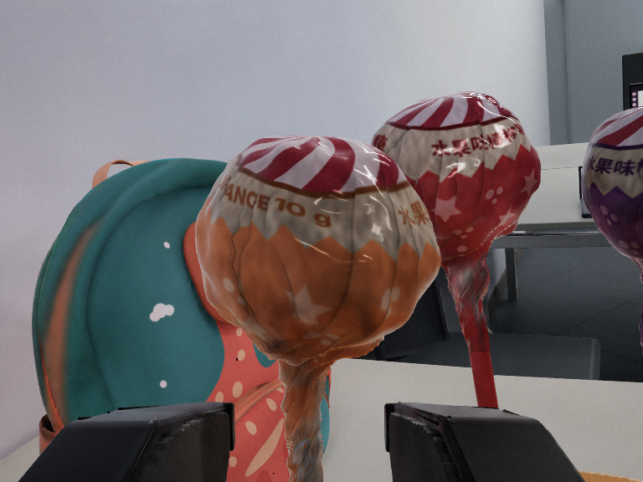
Q: Give me the range from the camera to the red lollipop near column 477, row 206.
a: 13.1 in
b: 3.8 in
c: 2.1 in
d: 7.1 in
A: b
Q: Identify whichever of pixel column 452, row 174 and the orange lollipop near column 313, row 217 lies farther from the camera.
a: the orange lollipop near column 313, row 217
b: pixel column 452, row 174
A: b
Q: What distance separates pixel column 604, row 436 from the camera?
a: 40.4 in
b: 20.1 in
A: b
